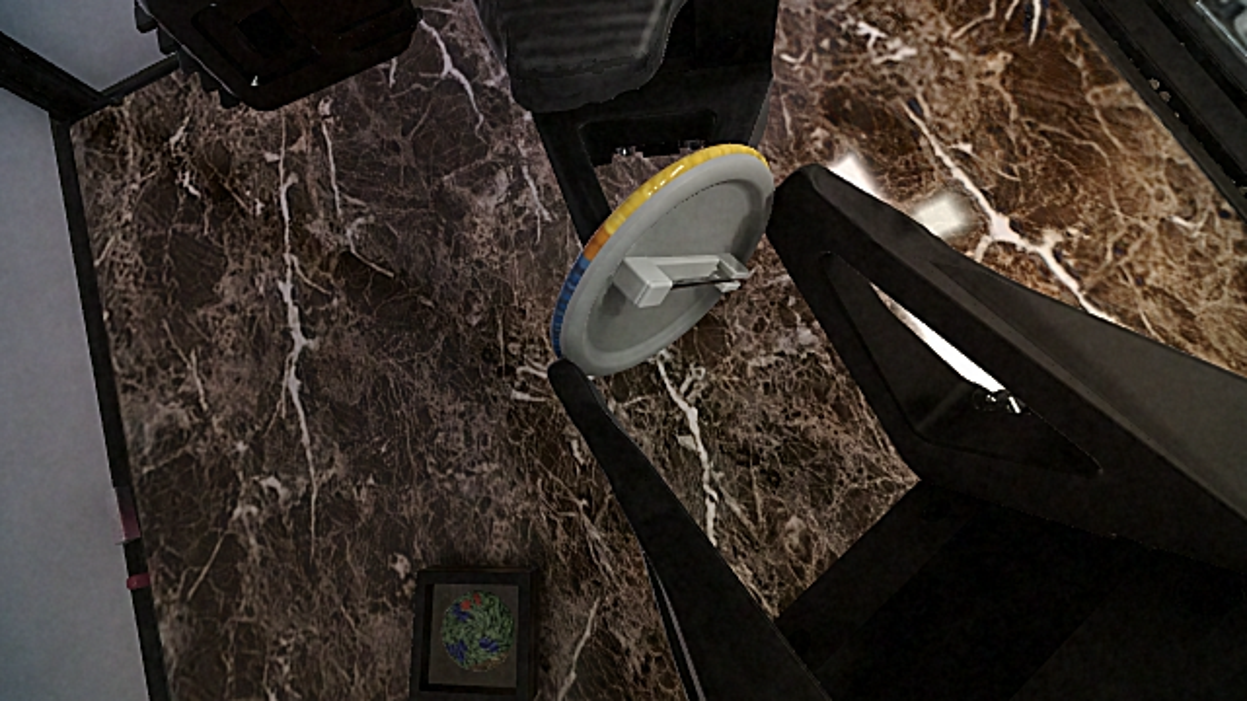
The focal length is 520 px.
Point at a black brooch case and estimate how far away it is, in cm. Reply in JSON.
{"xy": [503, 579], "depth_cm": 29.6}
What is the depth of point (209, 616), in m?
0.339
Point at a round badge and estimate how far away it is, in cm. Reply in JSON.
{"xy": [684, 240], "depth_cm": 7.8}
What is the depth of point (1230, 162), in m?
0.310
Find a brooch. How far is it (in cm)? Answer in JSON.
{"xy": [490, 633], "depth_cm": 29.7}
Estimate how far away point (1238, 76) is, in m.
0.314
